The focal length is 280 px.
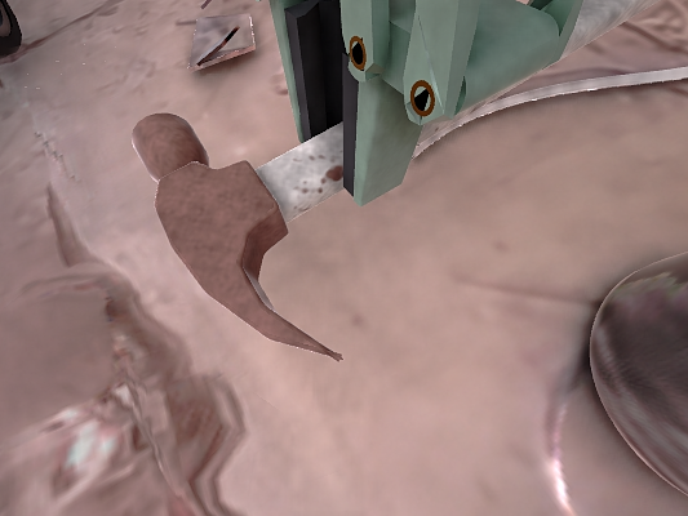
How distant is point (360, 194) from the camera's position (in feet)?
0.34

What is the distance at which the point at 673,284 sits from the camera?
0.425 ft

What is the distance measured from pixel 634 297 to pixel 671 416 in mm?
52

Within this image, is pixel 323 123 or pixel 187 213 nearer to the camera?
pixel 187 213

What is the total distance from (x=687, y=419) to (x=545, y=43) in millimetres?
142

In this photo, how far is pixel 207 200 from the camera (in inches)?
3.75

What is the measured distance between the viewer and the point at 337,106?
0.374 feet

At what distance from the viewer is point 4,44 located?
0.700 ft

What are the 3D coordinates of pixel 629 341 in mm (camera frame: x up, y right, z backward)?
(-37, 125, -133)

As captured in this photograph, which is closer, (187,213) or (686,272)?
(187,213)

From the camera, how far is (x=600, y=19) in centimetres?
14.2

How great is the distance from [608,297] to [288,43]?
19.8 centimetres

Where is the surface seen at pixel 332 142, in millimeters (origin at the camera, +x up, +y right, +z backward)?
(47, -7, -111)

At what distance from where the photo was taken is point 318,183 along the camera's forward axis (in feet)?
0.34

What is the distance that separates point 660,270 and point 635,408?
0.07 meters

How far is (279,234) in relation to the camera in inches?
4.33

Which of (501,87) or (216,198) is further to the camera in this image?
(216,198)
